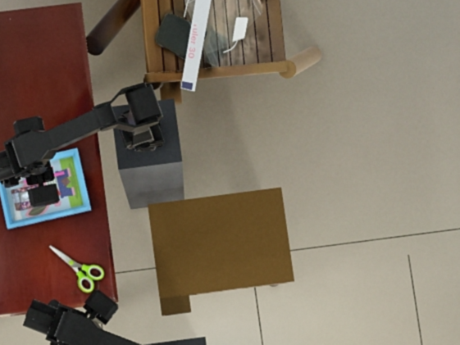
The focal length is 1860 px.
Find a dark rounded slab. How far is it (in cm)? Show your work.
Pixel: (177, 31)
Opposite edges: (168, 50), (184, 19)
Span in the image = sqrt((184 - 168)**2 + (50 - 19)**2) = 35 px
Actual span ~ 8.5 cm
Distance from the camera = focal length * actual span / span in the image = 1860 * 8.5 / 35 = 451.7 cm
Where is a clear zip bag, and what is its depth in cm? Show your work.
Pixel: (244, 2)
Opposite edges: (210, 3), (261, 13)
Span in the image = sqrt((261 - 210)**2 + (13 - 3)**2) = 52 px
Actual span ~ 12.3 cm
Distance from the camera = focal length * actual span / span in the image = 1860 * 12.3 / 52 = 440.0 cm
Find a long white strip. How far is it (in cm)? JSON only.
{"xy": [197, 27], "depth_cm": 441.9}
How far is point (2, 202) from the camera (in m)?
4.012
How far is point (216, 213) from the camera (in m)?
4.415
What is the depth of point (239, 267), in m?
4.392
